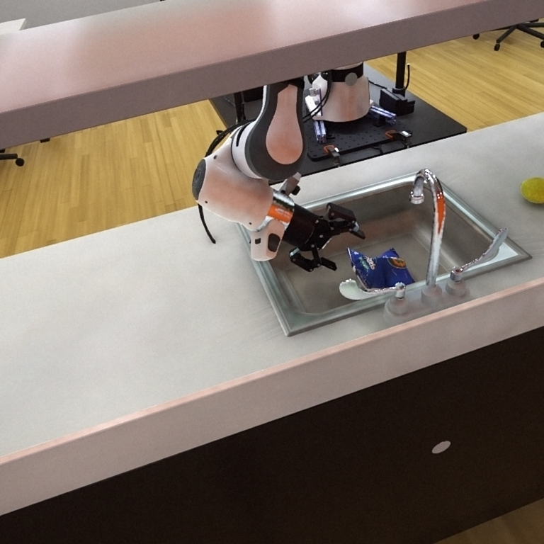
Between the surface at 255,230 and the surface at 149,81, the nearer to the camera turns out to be the surface at 149,81.
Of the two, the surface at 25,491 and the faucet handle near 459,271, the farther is the faucet handle near 459,271.
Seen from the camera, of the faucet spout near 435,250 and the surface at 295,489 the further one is the surface at 295,489.
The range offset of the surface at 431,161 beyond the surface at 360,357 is 50.6 cm.
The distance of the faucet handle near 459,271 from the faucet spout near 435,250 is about 9.1 cm.
